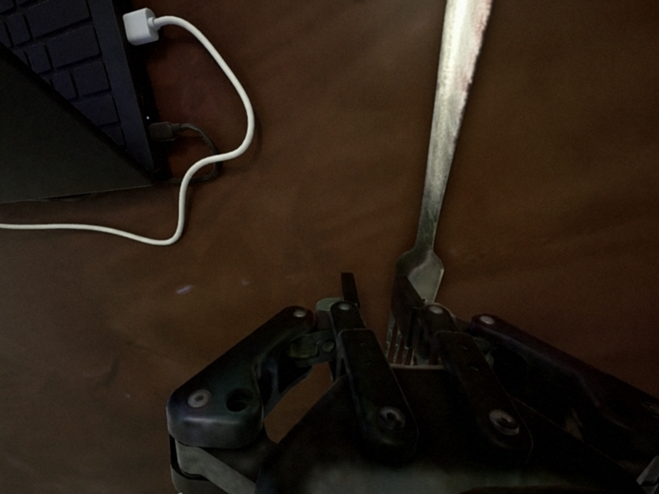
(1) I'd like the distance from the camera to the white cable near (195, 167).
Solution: Approximately 7.3 in
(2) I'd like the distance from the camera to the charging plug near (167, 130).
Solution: Approximately 7.1 in
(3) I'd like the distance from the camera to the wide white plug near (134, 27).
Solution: Approximately 6.7 in
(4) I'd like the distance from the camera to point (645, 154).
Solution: Approximately 5.1 in
